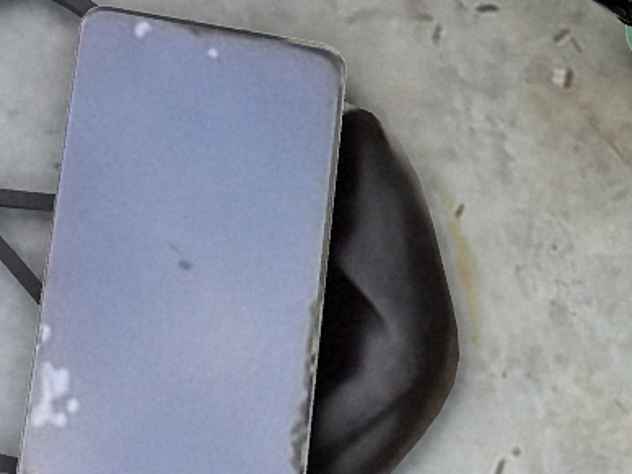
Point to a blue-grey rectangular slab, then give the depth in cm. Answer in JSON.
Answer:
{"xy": [225, 297], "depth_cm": 34.8}

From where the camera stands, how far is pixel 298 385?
1.135 feet

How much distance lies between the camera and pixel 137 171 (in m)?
0.350

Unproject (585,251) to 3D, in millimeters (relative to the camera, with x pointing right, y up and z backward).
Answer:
(77, -4, -379)

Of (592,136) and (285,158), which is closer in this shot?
(285,158)

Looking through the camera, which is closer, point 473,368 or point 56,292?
point 56,292

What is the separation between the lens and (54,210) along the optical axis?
1.138ft

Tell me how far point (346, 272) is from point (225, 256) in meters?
0.035

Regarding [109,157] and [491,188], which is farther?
[491,188]

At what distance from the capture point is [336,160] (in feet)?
1.170

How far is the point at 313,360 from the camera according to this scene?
0.347m

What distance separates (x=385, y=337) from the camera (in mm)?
363

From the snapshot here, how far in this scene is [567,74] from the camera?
38.7 centimetres

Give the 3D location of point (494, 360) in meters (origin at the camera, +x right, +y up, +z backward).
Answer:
(0.050, -0.034, -0.372)

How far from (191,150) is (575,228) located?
0.367 ft

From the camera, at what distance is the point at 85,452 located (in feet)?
1.108

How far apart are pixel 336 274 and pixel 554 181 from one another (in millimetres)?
70

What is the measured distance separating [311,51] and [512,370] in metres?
0.104
